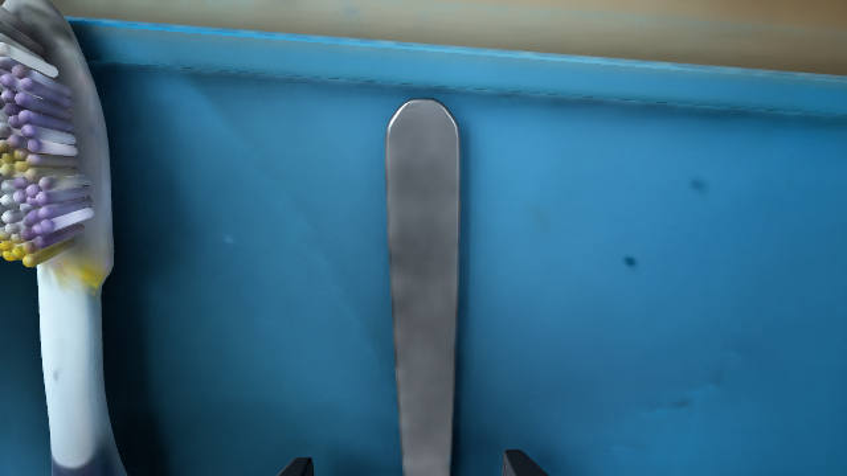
Question: For the next grasp on point x=31, y=415, shift left or shift right? Format: JSON
Answer: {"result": "left"}

Question: Right or left: which way to slide the gripper toward point x=162, y=74? Format: JSON
Answer: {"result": "left"}

Question: Compute the up-down displacement of point x=162, y=74 from the gripper's pointing axis in the gripper frame. (in millimeters) Format: JSON Use signs: + is down.
Answer: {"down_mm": -68}

